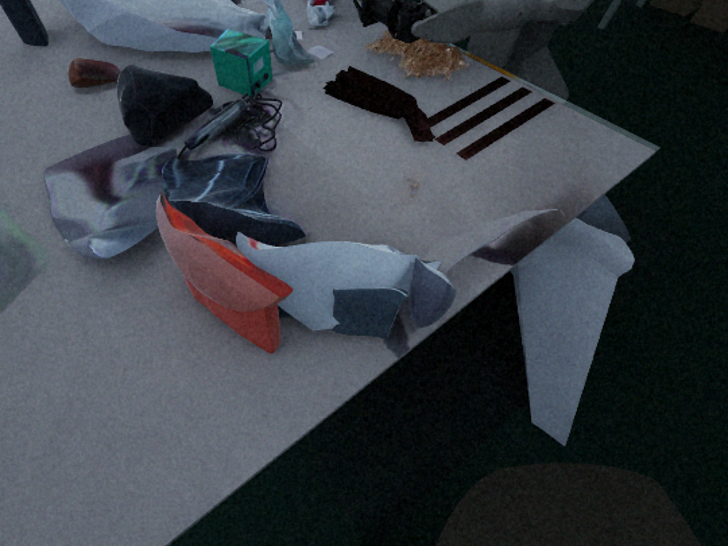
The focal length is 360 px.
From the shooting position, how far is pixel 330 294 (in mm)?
541

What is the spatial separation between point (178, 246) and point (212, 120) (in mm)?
499

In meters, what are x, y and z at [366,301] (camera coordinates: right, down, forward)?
(-0.001, 0.039, 0.501)

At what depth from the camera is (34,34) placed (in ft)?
3.213

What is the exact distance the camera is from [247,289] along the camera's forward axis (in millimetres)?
435

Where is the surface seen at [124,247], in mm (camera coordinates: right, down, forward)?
(-436, -47, 585)

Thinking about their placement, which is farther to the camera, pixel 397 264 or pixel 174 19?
pixel 174 19

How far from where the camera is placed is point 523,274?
1094 mm

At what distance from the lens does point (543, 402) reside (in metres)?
1.242

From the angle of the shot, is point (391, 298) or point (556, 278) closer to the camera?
point (391, 298)

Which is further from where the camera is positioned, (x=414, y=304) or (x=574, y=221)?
(x=574, y=221)

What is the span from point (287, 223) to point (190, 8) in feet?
2.713

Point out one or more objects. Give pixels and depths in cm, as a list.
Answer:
- crumpled grey sheet (89, 209): 67.2 cm
- dark brown strip (486, 88): 101.0 cm

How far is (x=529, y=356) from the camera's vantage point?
3.931 ft

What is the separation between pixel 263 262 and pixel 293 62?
0.765m

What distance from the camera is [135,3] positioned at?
913 millimetres

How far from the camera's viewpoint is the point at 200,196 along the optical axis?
0.634 meters

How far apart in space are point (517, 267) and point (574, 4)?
671mm
